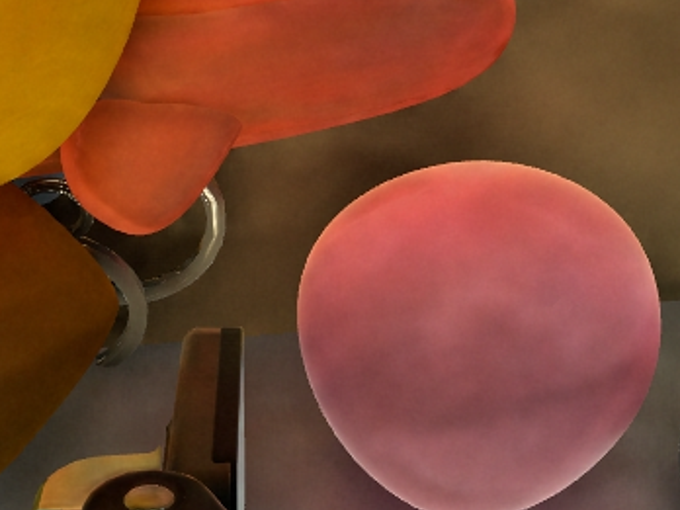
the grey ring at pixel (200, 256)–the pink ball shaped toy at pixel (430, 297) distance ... 47 mm
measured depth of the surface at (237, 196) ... 179 mm
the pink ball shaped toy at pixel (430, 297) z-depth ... 142 mm
